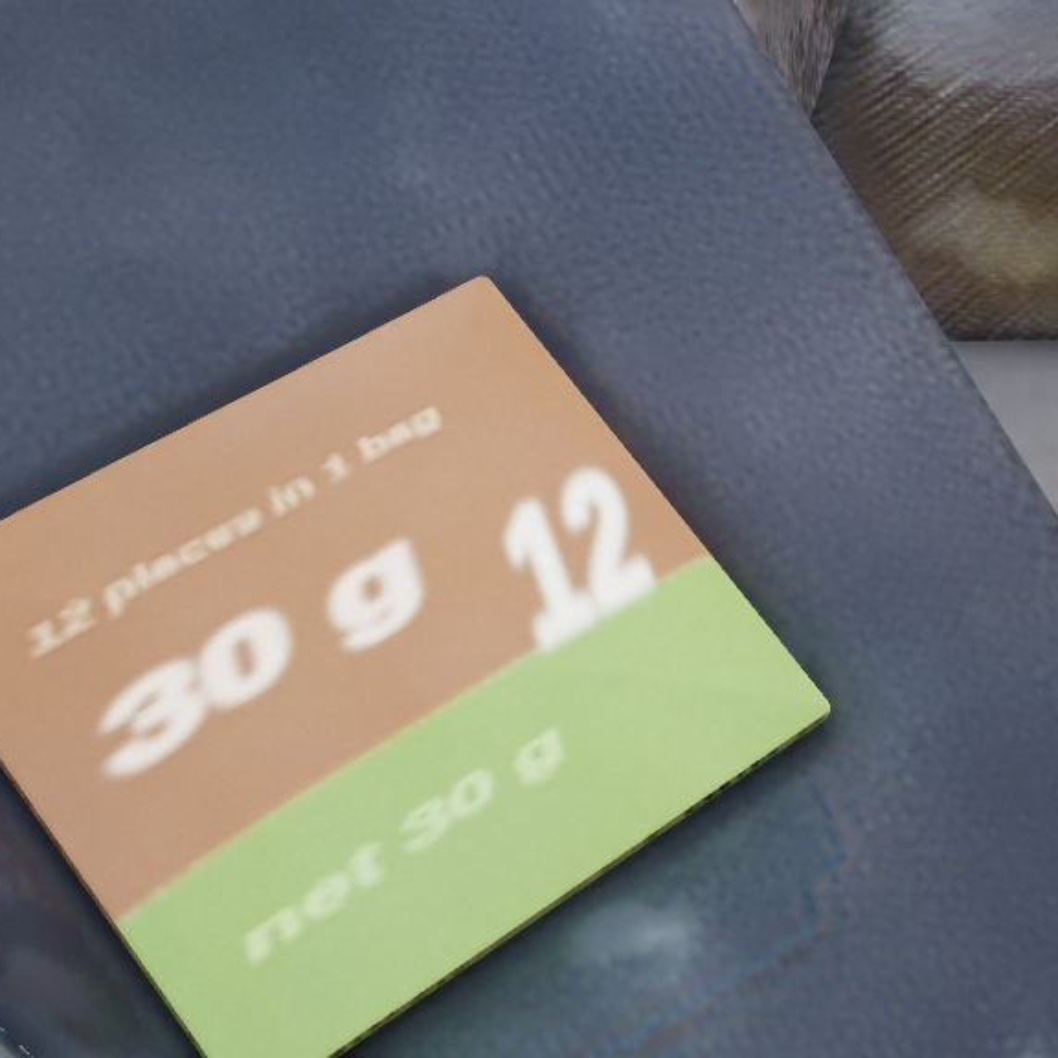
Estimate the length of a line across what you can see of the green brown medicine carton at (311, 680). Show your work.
True size ≈ 7.9 cm
Edges: (61, 854), (633, 457)
Size in pixels = √((633 - 61)² + (854 - 457)²) = 696 px
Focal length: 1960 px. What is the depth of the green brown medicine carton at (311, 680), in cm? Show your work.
Depth = focal length · true size / size in pixels = 1960 · 7.9 / 696 = 22.2 cm
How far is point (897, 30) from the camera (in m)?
0.88
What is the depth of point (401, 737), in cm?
21.8
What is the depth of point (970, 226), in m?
1.02
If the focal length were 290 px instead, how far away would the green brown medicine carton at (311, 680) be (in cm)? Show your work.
Depth = focal length · true size / size in pixels = 290 · 7.9 / 696 = 3.3 cm
